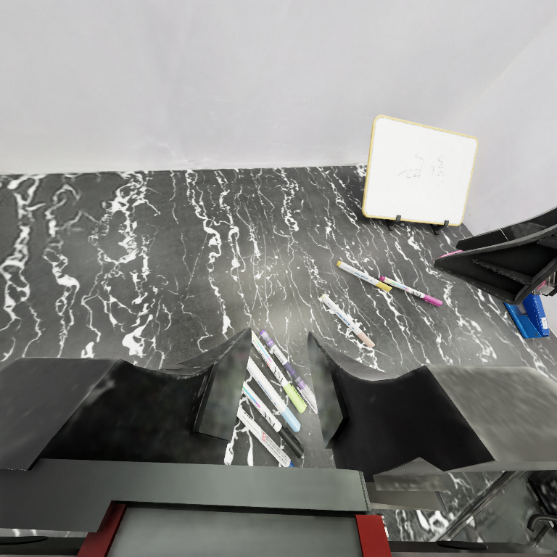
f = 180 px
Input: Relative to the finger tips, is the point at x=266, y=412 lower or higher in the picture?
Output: lower
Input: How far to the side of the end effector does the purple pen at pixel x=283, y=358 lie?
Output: right by 5 mm
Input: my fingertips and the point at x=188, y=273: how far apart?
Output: 236 mm
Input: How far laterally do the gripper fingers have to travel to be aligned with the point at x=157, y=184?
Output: left by 259 mm
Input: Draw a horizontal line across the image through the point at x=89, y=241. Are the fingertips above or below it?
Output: below
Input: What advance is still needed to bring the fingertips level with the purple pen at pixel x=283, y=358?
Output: 52 mm
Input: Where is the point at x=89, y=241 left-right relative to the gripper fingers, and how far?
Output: left by 319 mm
